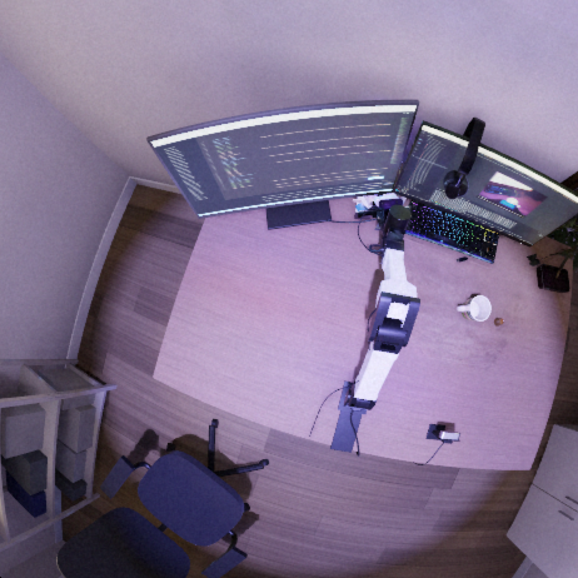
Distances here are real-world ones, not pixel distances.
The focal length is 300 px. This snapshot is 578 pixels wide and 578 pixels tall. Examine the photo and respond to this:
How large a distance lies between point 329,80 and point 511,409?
1.21 meters

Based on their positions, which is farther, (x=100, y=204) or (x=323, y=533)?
(x=100, y=204)

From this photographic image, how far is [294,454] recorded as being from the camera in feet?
5.21

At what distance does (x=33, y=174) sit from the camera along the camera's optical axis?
110.2 centimetres

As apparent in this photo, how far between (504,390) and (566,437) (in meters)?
1.21

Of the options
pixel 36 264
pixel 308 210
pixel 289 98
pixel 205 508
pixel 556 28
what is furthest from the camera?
pixel 36 264

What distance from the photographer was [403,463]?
1.51 m

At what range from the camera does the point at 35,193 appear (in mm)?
1164

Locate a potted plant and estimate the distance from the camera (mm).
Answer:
(557, 274), 831 mm

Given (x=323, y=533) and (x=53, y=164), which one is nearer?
(x=53, y=164)

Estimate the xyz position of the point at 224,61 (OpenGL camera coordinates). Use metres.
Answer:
(-0.184, 0.607, -0.644)

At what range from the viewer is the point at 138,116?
1.04 meters

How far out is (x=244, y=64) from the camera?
2.103 feet

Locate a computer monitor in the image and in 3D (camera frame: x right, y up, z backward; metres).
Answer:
[506, 184], at (0.572, 0.262, -0.619)

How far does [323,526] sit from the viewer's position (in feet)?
4.90

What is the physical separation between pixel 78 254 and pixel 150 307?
608 millimetres

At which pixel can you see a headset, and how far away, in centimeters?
(457,185), 65.3 centimeters

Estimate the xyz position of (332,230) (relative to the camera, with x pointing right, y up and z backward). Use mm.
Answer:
(144, 194, -991)

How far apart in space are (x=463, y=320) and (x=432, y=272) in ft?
0.66

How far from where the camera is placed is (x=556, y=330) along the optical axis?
84.0cm
